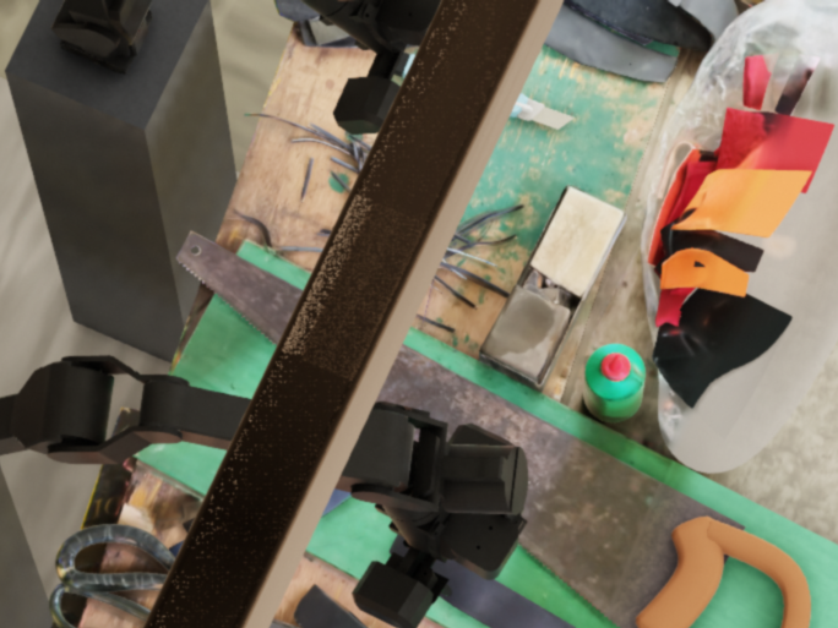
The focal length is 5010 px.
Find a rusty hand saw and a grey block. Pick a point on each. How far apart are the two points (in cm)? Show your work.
Rusty hand saw: at (575, 508), depth ≈ 440.1 cm
Grey block: at (537, 342), depth ≈ 441.6 cm
Gap across the image ≈ 15.0 cm
Depth gap = 441.6 - 440.1 = 1.5 cm
Total distance = √(gap across the image² + depth gap²) = √(15.0² + 1.5²) = 15.1 cm
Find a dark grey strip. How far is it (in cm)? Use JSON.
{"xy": [339, 622], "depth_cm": 435.4}
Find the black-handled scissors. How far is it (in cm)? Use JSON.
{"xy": [137, 539], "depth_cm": 440.3}
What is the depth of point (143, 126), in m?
4.52
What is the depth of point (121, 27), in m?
4.40
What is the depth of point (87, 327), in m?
5.29
